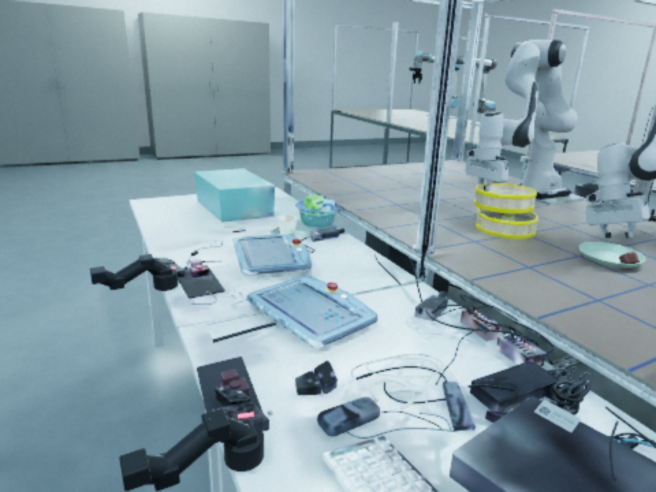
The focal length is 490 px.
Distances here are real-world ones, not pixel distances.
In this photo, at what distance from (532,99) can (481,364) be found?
3.760ft

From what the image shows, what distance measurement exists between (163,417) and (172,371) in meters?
0.320

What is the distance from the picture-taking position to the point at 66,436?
1.932m

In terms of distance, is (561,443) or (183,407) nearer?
(561,443)

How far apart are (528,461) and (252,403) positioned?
0.509m

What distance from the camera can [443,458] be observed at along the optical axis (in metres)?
0.862

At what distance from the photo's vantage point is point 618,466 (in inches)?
30.57

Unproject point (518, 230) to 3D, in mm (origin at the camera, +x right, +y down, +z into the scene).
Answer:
(686, -57, 1714)

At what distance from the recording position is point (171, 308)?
1.357 metres

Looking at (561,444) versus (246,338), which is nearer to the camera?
(561,444)

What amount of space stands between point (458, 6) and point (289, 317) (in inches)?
37.41

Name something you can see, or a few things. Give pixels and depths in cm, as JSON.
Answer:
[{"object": "teach pendant", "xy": [294, 302], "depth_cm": 133.1}, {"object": "dark handheld gadget", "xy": [353, 413], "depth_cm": 93.5}, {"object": "teal box", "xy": [227, 186], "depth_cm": 200.3}]

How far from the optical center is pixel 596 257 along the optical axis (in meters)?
1.558

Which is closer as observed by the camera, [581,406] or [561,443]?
[561,443]

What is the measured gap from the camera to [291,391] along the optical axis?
1032mm

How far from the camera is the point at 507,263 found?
1.511 m

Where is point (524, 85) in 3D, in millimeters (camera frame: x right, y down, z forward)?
(753, -616, 1826)

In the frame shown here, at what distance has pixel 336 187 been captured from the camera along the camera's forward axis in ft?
7.619
